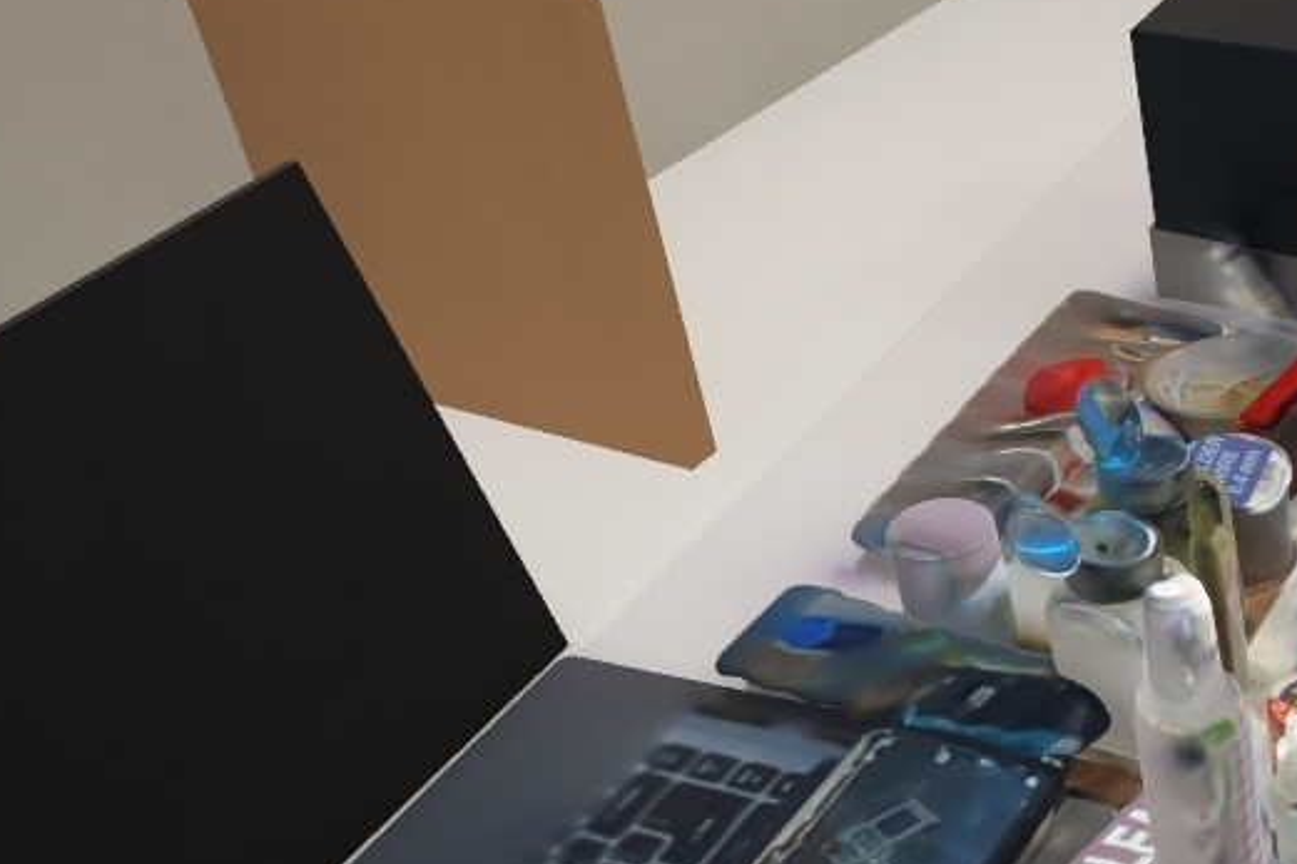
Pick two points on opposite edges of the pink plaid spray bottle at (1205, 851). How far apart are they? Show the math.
Actual span ≈ 3.4 cm
Edges: (1155, 859), (1264, 843)
Span in pixels = √((1264 − 1155)² + (859 − 843)²) = 110 px
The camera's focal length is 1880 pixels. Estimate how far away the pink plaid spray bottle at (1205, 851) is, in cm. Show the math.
Depth = focal length × actual span ÷ span in pixels = 1880 × 3.4 ÷ 110 = 58.1 cm
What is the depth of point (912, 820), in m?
0.68
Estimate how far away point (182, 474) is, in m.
0.70
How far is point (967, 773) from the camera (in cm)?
69.5
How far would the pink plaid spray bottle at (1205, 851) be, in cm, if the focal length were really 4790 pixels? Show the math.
Depth = focal length × actual span ÷ span in pixels = 4790 × 3.4 ÷ 110 = 148.1 cm
